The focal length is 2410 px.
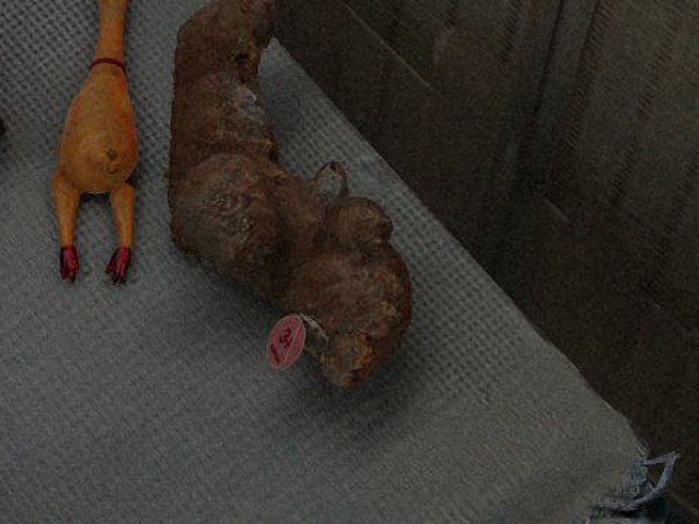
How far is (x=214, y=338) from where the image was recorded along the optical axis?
2089 mm

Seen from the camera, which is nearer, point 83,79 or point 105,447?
point 105,447

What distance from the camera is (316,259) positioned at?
79.07 inches

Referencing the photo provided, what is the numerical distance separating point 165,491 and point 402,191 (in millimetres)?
353

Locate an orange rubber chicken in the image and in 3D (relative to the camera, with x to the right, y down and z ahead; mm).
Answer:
(89, 147), at (-226, -99, 2096)

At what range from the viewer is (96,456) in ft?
6.68

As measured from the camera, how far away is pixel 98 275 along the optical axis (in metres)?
2.11

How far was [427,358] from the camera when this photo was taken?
6.865 feet

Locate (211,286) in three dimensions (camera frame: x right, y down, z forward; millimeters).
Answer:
(-120, 21, 2111)

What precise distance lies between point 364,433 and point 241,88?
12.28 inches

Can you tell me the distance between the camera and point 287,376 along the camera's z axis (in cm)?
207.8

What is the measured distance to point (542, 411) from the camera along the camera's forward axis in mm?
2078

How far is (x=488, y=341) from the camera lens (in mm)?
2104

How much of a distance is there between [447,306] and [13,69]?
453 mm

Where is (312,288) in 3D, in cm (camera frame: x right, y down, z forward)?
(-3.1, 2.2, 199.1)

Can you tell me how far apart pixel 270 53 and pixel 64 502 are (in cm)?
47.0

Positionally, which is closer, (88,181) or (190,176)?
(190,176)
